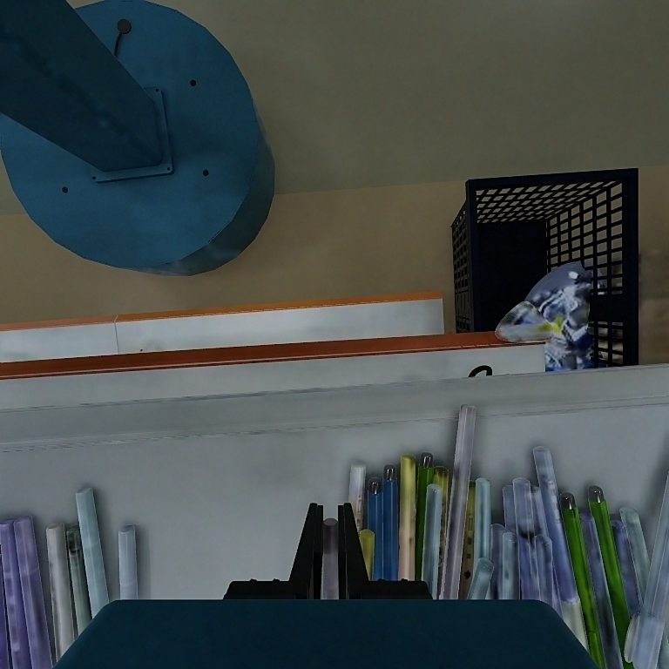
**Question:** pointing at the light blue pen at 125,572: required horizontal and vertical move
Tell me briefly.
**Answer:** Translate 12.6 centimetres left and 4.4 centimetres down.

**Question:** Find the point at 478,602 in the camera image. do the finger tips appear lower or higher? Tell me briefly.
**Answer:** The finger tips are higher in the camera image.

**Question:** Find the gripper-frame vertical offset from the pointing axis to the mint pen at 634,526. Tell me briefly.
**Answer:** Go 1.4 centimetres down.

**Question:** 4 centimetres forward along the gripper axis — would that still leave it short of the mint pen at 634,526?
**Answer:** nope

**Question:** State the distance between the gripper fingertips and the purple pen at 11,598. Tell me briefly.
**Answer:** approx 20.7 centimetres

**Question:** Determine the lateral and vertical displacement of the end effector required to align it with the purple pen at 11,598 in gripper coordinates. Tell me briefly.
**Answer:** Move 19.6 centimetres left and 6.0 centimetres down.

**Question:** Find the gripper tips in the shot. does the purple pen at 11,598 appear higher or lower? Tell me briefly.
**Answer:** In the shot, the purple pen at 11,598 appears lower than the gripper tips.

